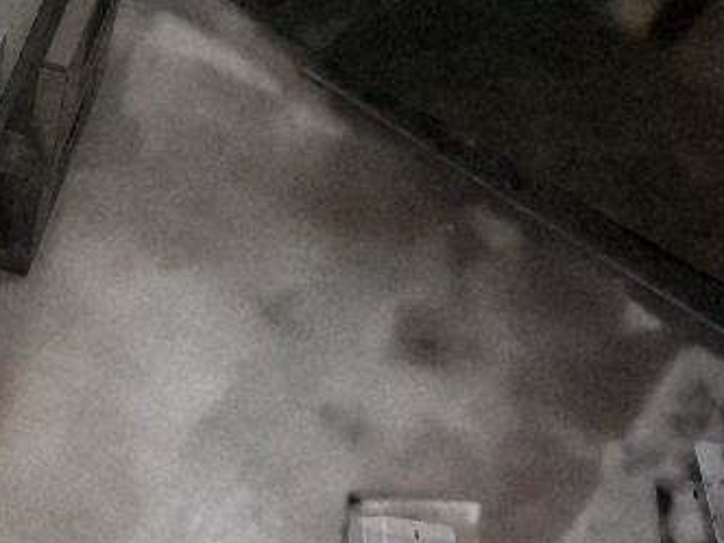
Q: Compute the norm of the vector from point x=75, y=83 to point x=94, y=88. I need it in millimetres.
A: 155 millimeters
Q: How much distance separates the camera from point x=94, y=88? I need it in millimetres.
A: 1008 millimeters
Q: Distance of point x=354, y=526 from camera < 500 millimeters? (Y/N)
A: N
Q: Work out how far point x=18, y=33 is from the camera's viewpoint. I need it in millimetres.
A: 886 millimeters
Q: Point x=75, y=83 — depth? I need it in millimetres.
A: 854 millimeters
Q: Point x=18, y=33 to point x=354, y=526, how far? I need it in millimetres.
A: 310 millimeters
